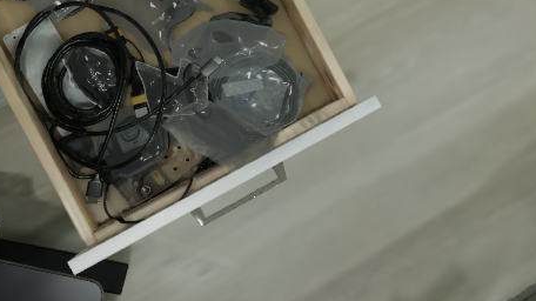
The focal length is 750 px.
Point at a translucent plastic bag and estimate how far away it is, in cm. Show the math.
Location: (188, 124)
Edge pixels: (210, 159), (228, 108)
Apparent size = √((228 - 210)² + (159 - 108)²) = 54 px
True size ≈ 7.3 cm
Distance from the camera = focal length × true size / apparent size = 750 × 7.3 / 54 = 101.4 cm
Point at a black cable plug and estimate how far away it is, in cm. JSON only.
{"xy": [96, 186], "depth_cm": 101.7}
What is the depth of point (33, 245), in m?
1.665
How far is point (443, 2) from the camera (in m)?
2.010
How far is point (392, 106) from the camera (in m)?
1.954
